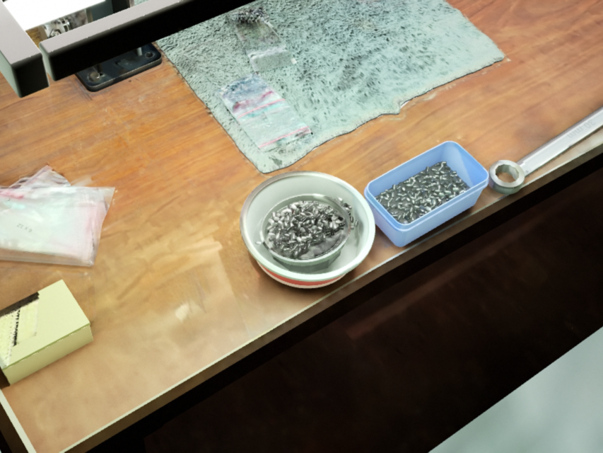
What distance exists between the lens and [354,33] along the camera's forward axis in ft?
3.803

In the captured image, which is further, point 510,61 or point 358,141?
point 510,61

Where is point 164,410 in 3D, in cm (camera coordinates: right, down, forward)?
(-14.1, 18.9, 86.1)

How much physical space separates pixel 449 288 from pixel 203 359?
1068 mm

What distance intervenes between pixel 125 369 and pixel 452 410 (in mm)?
975

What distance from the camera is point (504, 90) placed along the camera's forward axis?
3.678 feet

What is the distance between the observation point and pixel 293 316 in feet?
2.914

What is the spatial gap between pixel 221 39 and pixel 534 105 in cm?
42.5

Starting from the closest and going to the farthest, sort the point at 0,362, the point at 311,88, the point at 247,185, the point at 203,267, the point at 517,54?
1. the point at 0,362
2. the point at 203,267
3. the point at 247,185
4. the point at 311,88
5. the point at 517,54

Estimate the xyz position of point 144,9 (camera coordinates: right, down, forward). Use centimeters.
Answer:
(-8.9, -12.2, 47.1)

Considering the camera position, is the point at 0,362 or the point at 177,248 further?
the point at 177,248

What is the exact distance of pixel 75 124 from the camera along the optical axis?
1.028m

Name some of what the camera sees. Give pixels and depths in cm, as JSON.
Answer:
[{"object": "small zip bag", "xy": [49, 178], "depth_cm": 97.3}, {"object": "blue plastic box", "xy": [477, 177], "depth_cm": 98.4}, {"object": "round whitish container", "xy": [322, 232], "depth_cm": 92.0}]

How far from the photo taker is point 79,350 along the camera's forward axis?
0.847 m

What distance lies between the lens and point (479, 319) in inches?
70.53

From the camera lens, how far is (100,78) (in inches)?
41.93

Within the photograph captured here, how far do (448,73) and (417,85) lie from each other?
51 millimetres

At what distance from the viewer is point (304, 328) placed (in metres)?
0.931
